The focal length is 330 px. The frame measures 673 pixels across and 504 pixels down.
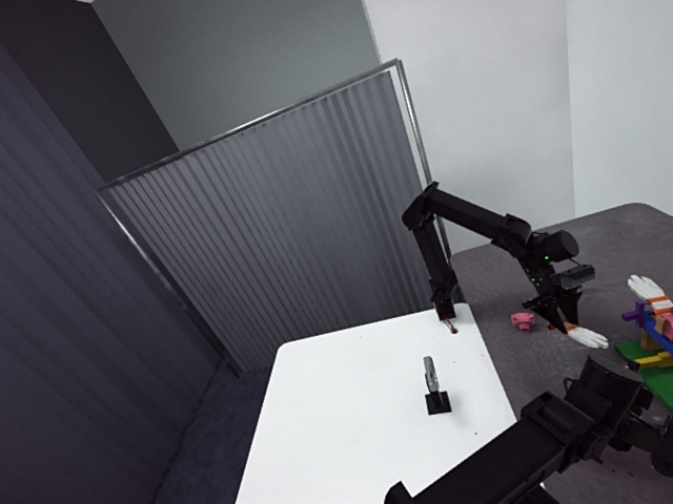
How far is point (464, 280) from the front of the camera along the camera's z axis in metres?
1.224

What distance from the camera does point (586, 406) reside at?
44.1 cm

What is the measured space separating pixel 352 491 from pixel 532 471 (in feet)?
1.730

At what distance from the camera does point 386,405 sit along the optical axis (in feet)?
2.999

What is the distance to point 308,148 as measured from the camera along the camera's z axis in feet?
5.010

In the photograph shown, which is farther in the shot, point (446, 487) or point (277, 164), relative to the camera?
point (277, 164)

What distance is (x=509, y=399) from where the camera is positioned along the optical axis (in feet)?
2.645

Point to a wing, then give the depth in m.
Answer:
(579,335), 0.728 m

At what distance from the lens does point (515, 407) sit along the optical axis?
785 millimetres

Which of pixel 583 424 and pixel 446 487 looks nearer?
pixel 446 487

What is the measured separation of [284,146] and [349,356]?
3.211ft

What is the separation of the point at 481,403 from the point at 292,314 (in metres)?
1.371

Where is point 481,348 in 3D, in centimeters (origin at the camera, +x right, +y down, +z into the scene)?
(41.9, 27.9, 96.0)

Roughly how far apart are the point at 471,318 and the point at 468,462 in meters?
0.729

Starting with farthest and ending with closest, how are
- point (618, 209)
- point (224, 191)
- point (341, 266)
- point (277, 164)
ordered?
point (341, 266) → point (224, 191) → point (277, 164) → point (618, 209)

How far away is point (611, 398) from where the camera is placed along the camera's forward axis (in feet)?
1.404

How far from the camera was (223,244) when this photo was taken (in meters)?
1.830

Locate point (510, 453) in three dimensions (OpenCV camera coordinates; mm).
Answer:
(206, 238, 391)
